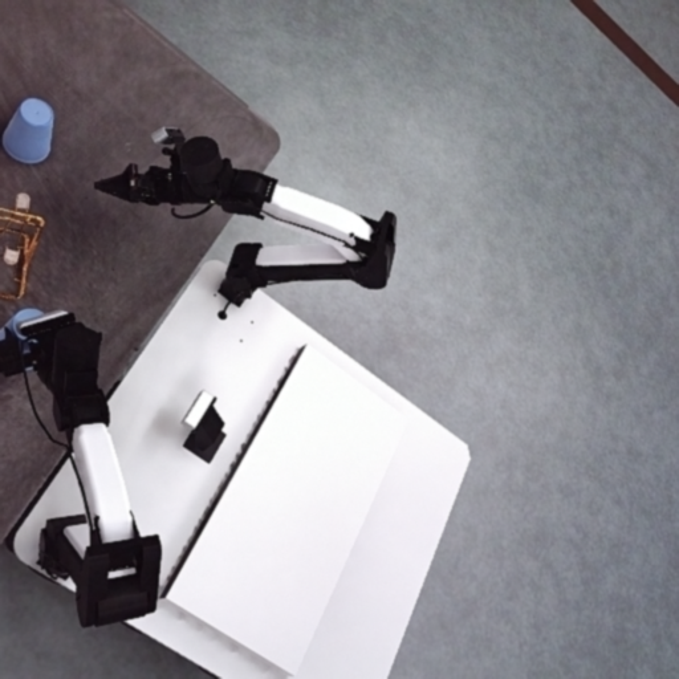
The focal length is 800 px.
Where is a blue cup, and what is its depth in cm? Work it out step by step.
Pixel: (35, 134)
Opposite edges: (6, 128), (51, 133)
Size in pixels = √((51 - 6)² + (133 - 128)²) = 45 px
Actual size ≈ 8.0 cm
Depth = focal length × actual size / size in pixels = 800 × 8.0 / 45 = 142.2 cm
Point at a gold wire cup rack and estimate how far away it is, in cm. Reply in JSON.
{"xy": [13, 256], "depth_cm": 125.6}
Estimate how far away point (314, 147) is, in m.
2.803
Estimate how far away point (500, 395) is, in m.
2.875
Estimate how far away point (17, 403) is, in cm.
132.6
